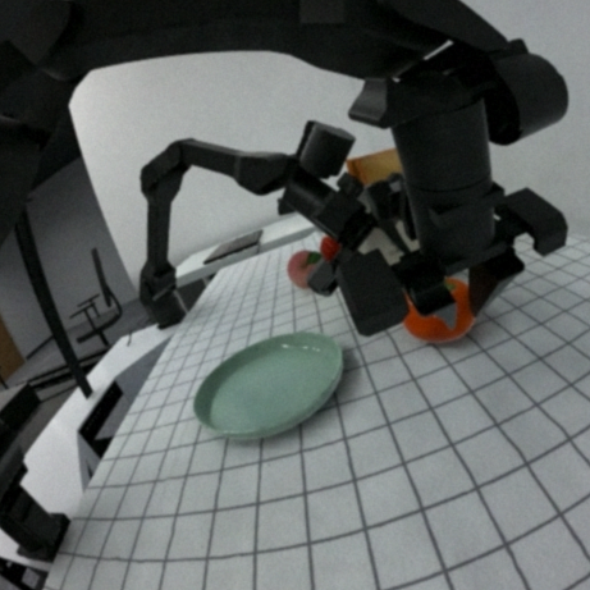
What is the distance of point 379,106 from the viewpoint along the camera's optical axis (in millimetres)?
136

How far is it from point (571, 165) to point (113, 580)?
2.666ft

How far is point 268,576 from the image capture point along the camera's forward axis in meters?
0.161

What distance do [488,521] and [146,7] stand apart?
335mm

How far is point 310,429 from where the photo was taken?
289 mm

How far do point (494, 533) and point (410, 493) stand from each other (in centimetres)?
6.5

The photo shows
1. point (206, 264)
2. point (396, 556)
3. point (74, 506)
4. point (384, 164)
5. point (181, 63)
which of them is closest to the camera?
point (396, 556)

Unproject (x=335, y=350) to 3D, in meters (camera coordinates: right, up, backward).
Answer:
(0.047, -0.064, -0.377)

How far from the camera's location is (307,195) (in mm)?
421

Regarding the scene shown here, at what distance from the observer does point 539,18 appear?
0.296 meters

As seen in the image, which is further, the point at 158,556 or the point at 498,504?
the point at 158,556

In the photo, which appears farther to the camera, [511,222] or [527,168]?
[527,168]

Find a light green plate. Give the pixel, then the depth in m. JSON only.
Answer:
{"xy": [282, 389], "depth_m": 0.358}

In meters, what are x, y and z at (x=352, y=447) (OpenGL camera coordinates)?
(0.046, -0.126, -0.250)

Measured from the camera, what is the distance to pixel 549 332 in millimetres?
269

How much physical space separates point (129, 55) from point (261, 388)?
0.344 meters

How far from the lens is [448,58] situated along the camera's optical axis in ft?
0.465

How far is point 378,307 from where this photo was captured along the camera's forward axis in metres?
0.210
